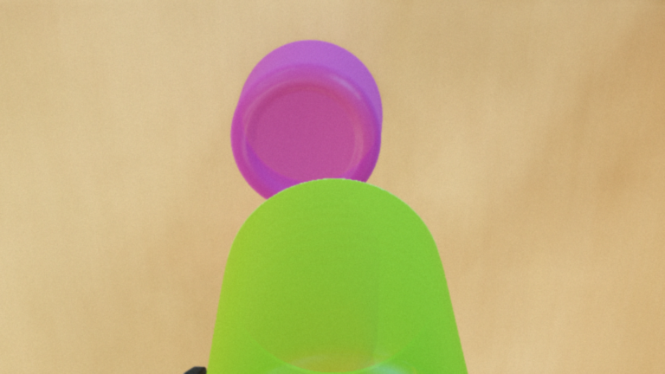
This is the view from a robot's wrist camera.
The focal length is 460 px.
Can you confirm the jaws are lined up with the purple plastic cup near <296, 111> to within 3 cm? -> No
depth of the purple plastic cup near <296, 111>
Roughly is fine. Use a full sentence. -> From where the picture was taken, the purple plastic cup near <296, 111> is about 16 cm away.
